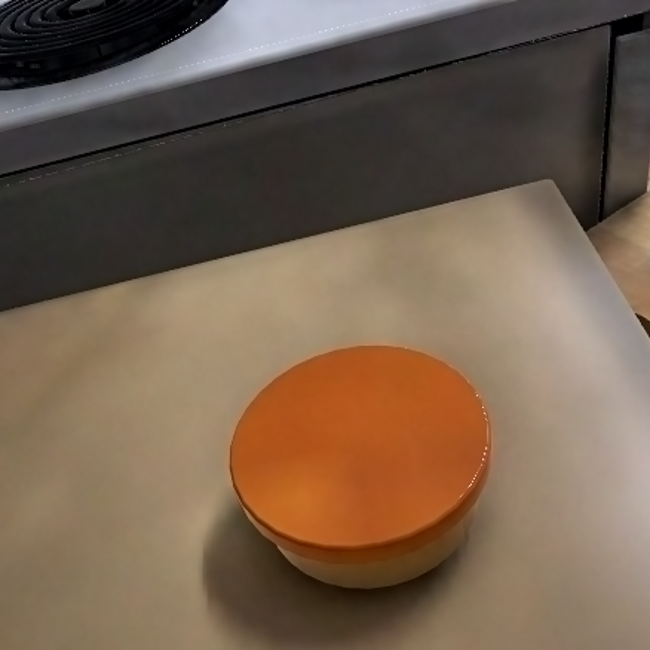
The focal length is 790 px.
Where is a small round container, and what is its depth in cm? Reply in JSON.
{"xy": [416, 450], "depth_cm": 22.1}
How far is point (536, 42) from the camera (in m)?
0.53
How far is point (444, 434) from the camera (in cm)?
22.3
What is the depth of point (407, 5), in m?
0.53
